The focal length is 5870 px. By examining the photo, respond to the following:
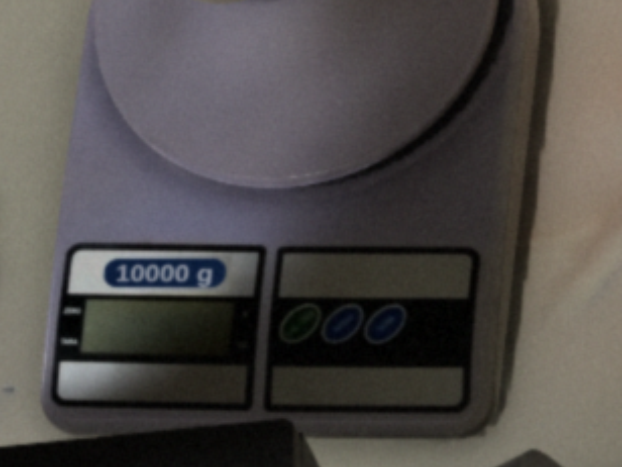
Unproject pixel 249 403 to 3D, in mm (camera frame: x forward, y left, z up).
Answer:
(1992, 21, -58)

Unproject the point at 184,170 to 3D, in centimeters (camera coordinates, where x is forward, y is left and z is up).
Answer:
(202.8, 4.4, 2.2)

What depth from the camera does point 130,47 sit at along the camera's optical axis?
2038 mm

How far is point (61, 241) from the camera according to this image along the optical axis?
6.654ft

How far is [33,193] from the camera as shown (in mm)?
2066

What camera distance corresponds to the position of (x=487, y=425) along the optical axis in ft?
6.490

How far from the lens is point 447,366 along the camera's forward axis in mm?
1978

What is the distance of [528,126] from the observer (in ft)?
6.650

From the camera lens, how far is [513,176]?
200.5 cm

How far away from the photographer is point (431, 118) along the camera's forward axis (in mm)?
1999

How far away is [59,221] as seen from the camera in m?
2.033
